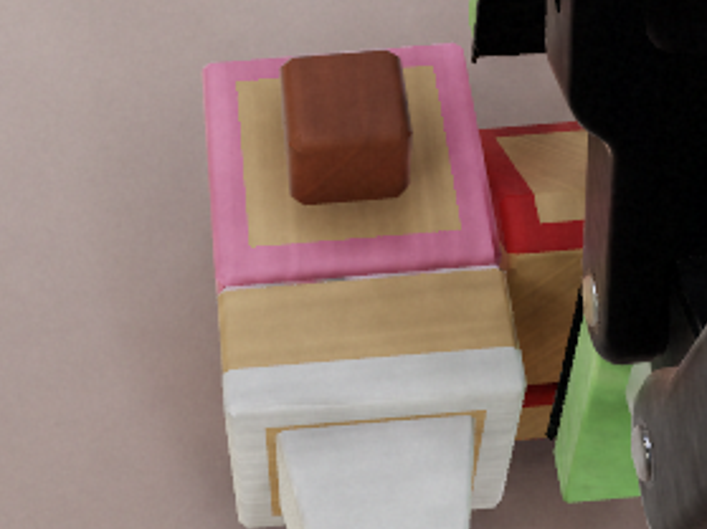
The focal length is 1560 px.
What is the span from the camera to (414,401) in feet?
0.53

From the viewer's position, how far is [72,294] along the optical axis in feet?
0.73

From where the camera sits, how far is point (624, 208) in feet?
0.42

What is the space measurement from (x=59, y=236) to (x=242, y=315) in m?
0.07

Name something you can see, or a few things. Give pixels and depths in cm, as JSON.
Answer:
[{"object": "white tapered block", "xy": [371, 484], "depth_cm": 16.3}, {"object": "wooden toy block assembly", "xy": [335, 208], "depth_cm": 17.4}]

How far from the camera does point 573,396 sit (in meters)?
0.17

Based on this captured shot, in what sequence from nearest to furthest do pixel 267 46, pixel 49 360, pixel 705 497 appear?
pixel 705 497 → pixel 49 360 → pixel 267 46

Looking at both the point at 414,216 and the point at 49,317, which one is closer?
the point at 414,216

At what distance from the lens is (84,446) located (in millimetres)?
211

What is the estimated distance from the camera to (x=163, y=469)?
20.9 cm

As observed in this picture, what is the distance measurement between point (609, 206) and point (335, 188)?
47mm

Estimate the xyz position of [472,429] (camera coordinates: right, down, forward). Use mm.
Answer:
(13, 17, 166)

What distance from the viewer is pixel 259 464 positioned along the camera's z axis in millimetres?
171

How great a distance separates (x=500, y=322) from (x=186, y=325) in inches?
2.66

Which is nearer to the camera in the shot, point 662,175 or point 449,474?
point 662,175

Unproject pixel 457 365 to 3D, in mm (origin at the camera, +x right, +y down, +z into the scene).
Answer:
(11, 11, 163)

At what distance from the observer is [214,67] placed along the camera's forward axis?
7.26 inches

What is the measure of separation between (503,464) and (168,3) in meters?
0.11
